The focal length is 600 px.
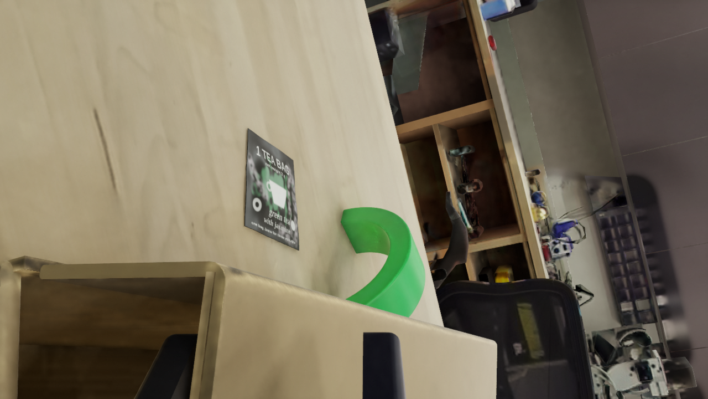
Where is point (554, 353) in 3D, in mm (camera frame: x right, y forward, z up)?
(632, 1898, -486)

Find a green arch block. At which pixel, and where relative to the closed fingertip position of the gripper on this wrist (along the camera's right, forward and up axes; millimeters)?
(388, 239), offset (43, 394, 1)

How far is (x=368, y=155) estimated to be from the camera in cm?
67.6

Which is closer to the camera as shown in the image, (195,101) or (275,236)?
(195,101)

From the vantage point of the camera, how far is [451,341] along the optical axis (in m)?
0.268

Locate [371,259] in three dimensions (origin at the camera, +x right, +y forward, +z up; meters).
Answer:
(0.017, 0.602, -0.060)

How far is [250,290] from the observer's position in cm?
11.2

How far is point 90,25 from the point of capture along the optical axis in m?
0.289

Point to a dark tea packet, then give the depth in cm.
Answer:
(272, 164), 43.3 cm

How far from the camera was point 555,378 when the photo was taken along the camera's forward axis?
6.204 feet

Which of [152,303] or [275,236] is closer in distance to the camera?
[152,303]

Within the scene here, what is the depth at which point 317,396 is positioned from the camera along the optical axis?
13.8cm

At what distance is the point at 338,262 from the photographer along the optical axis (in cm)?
51.7

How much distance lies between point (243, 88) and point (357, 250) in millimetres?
203

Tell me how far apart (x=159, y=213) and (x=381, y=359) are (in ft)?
0.745

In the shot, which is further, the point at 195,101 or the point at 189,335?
the point at 195,101

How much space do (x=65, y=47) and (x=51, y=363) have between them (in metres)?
0.138

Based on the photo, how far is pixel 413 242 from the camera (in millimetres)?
489

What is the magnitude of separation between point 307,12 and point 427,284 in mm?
389
